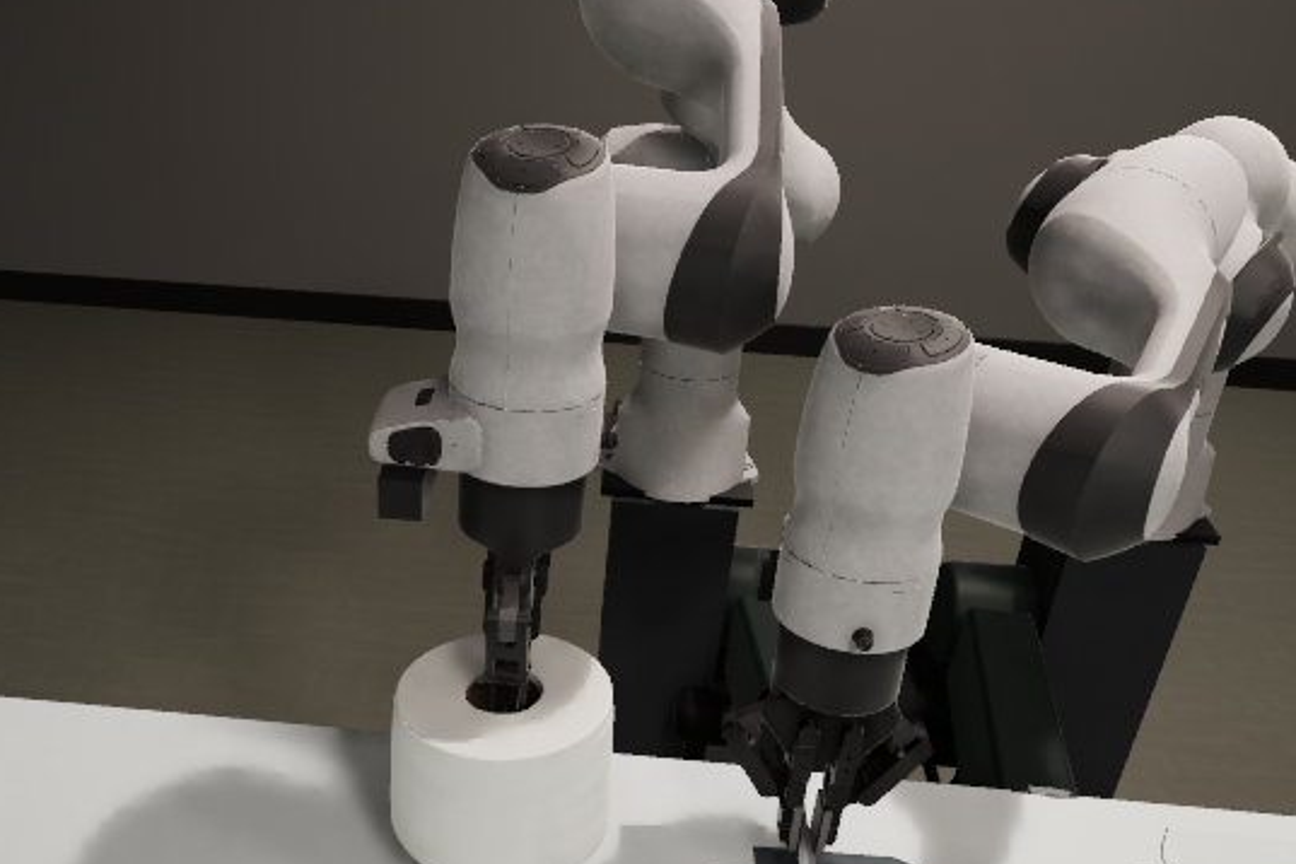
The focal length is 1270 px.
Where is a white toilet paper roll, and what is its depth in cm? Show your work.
Pixel: (515, 775)
Opposite edges: (390, 760), (612, 760)
Size in pixels = 612 - 390 = 222 px
Real size: about 13.4 cm
Distance = focal length * real size / size in pixels = 1270 * 13.4 / 222 = 76.7 cm
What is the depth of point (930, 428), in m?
0.646
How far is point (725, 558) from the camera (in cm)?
144.1
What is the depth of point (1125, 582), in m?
1.398
